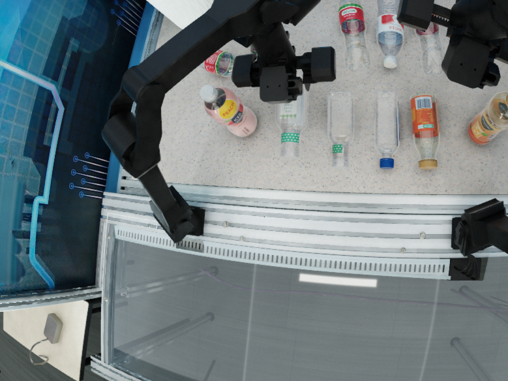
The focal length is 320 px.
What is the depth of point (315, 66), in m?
0.507
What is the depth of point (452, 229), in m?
0.542
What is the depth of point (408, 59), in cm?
65.8
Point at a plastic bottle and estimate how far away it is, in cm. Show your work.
Location: (233, 107)
Opposite edges: (221, 124), (241, 100)
Apparent size = √((241 - 221)² + (124 - 100)²) = 31 px
True size ≈ 6.5 cm
Distance from the camera = focal length · true size / apparent size = 320 · 6.5 / 31 = 67.1 cm
